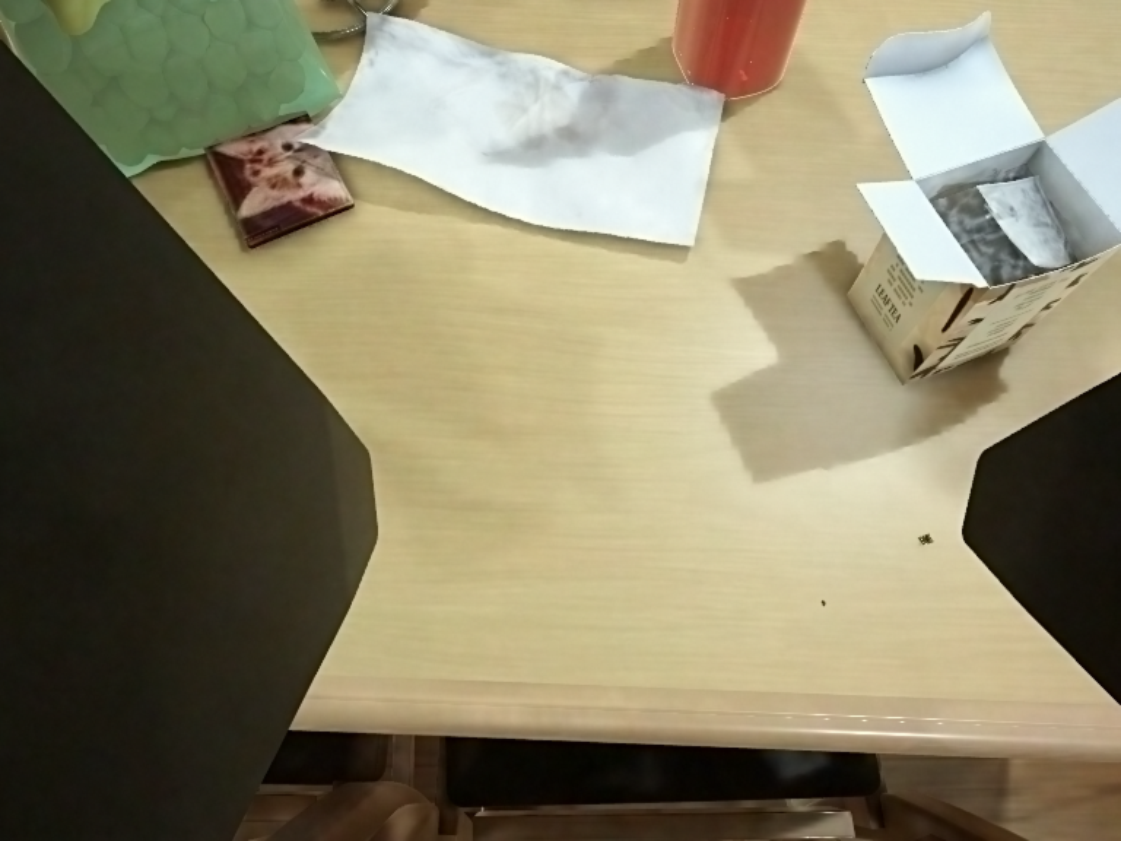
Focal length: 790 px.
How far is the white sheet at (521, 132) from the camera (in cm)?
56.6
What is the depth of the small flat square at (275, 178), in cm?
52.4
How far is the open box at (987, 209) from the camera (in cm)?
43.0
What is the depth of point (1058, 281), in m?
0.400
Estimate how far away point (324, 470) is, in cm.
7.4
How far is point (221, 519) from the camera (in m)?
0.054
